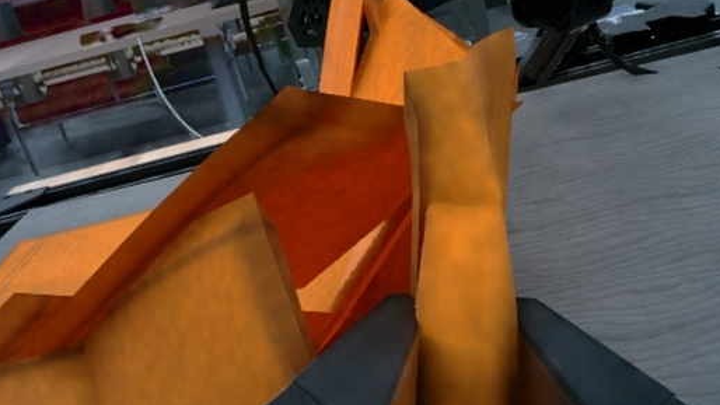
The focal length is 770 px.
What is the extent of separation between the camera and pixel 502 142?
0.16 metres

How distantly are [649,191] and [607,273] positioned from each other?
62 millimetres

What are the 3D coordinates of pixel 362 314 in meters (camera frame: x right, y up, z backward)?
(0.001, -0.028, -0.193)

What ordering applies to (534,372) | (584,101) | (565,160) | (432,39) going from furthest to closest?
(584,101)
(565,160)
(432,39)
(534,372)

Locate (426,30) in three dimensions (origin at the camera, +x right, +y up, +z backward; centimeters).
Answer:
(2.2, 5.7, -25.6)

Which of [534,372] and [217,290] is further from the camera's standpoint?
[217,290]

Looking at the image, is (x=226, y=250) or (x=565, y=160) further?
(x=565, y=160)

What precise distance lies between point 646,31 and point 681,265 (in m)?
0.48

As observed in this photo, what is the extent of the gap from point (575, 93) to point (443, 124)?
1.117 feet

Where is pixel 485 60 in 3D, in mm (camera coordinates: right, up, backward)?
(22, 25, -137)

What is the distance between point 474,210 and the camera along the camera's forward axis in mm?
100

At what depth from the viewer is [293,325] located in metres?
0.11

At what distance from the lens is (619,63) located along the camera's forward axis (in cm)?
42.7

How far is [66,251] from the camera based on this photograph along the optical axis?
0.38m

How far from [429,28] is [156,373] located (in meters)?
0.16

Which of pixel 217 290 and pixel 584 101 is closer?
pixel 217 290

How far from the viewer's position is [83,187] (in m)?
0.72

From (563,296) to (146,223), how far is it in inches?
6.24

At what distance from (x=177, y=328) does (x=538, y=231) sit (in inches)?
7.41

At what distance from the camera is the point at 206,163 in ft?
0.36

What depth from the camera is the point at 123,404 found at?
135 millimetres

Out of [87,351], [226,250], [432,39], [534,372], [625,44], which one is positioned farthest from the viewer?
[625,44]

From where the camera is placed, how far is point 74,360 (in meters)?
0.14
